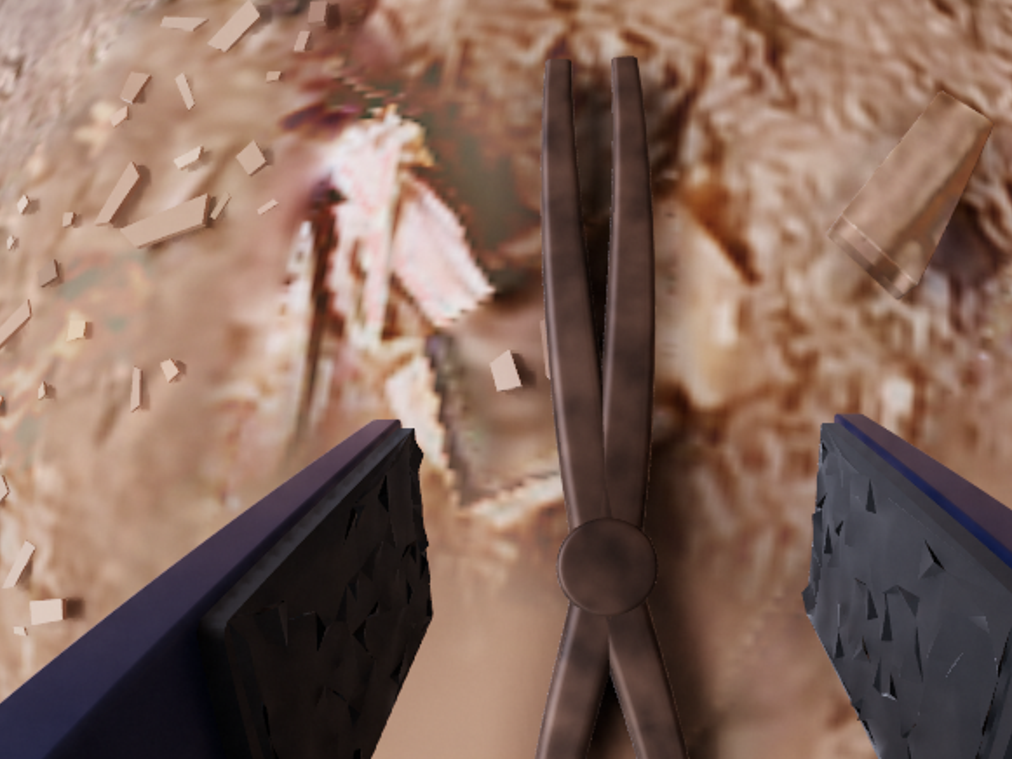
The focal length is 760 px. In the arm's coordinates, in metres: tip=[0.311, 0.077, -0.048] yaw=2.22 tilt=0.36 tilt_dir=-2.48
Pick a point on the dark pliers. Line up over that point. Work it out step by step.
Dark pliers: pixel (610, 436)
Where the gripper would land: (617, 522)
Error right in the image ≈ -0.001 m
Error up in the image ≈ 0.013 m
Image right, in the arm's axes = (cos(yaw), sin(yaw)) = (cos(2.22), sin(2.22)) = (-0.605, 0.797)
Image up, in the arm's axes = (-sin(yaw), cos(yaw)) = (-0.797, -0.605)
Move = error right · image right + error up · image up = -0.001 · (-0.605, 0.797) + 0.013 · (-0.797, -0.605) = (-0.010, -0.009) m
Goal = tip + move = (0.311, 0.077) + (-0.010, -0.009) = (0.301, 0.068) m
Length of the move = √((-0.010)² + (-0.009)²) = 0.013 m
Lined up already (within 0.02 m)? 0.013 < 0.02, so yes
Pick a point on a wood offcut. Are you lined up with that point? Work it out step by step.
Wood offcut: pixel (871, 230)
Where the gripper would land: (617, 522)
Error right in the image ≈ 0.044 m
Error up in the image ≈ 0.048 m
Image right, in the arm's axes = (cos(yaw), sin(yaw)) = (cos(2.22), sin(2.22)) = (-0.605, 0.797)
Image up, in the arm's axes = (-sin(yaw), cos(yaw)) = (-0.797, -0.605)
Move = error right · image right + error up · image up = 0.044 · (-0.605, 0.797) + 0.048 · (-0.797, -0.605) = (-0.065, 0.006) m
Goal = tip + move = (0.311, 0.077) + (-0.065, 0.006) = (0.246, 0.083) m
Length of the move = √((-0.065)² + 0.006²) = 0.065 m
Lined up (within 0.02 m)? 0.065 ≥ 0.02, so no
